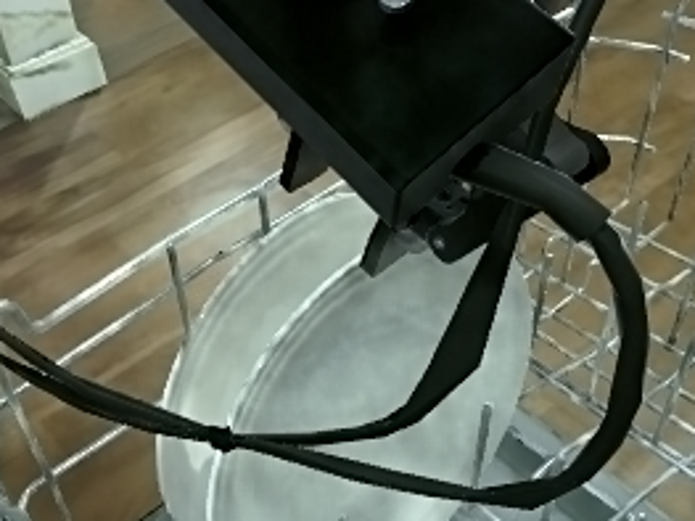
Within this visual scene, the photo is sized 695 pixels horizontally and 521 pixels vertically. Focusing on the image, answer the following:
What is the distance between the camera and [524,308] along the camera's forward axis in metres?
0.444

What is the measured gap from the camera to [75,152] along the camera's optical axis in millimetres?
1706

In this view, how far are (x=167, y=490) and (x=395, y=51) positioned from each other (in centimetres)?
28.0

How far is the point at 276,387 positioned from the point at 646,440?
233mm

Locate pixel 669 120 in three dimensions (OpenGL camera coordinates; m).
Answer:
(0.592, 0.261, -1.741)

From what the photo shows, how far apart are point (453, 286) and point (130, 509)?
33.32 inches

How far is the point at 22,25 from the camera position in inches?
65.73

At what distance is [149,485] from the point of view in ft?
3.755

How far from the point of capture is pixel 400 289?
388 mm

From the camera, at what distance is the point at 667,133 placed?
171.1 centimetres

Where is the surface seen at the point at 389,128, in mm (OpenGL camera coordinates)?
(6, 20, -137)

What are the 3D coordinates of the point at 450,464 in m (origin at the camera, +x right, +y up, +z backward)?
(0.053, -0.109, -0.470)

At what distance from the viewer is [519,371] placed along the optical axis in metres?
0.466

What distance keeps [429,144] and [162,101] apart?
5.829 feet

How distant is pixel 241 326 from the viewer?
0.382 m

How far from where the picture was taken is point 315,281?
1.334 ft

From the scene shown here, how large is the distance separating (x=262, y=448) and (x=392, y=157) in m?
0.103

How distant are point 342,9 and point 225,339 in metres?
0.250
